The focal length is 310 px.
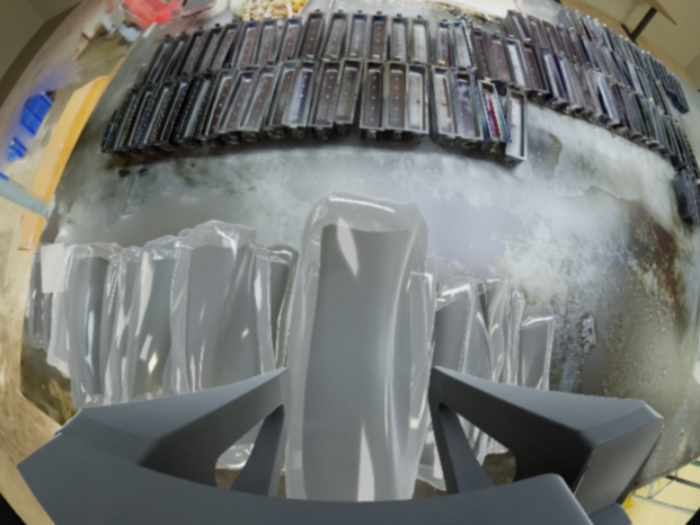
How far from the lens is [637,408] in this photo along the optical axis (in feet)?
0.096

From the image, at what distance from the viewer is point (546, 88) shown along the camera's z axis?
393 mm

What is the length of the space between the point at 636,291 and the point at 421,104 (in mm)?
454

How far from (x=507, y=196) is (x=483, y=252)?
95mm

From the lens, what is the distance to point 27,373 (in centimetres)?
31.6

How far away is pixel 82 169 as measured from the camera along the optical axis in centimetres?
40.4

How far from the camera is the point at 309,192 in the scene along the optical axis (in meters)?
0.383

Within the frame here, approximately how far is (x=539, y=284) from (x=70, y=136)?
1.251 metres

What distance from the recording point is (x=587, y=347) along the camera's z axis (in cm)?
33.2

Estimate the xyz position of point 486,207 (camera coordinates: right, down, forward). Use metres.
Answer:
(0.180, -0.072, 0.378)

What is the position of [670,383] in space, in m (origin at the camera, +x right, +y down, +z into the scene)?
(0.569, 0.219, 0.308)

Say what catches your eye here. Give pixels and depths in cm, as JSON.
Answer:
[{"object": "packed component", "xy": [362, 291], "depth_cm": 9.6}, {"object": "narrow rectangular metal tray", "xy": [501, 61], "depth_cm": 41.4}]

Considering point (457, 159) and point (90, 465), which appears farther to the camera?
point (457, 159)

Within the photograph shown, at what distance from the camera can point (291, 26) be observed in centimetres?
43.0

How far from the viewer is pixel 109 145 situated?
1.221 ft

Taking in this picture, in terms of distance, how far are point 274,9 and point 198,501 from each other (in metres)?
0.677

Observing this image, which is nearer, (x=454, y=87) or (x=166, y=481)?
(x=166, y=481)
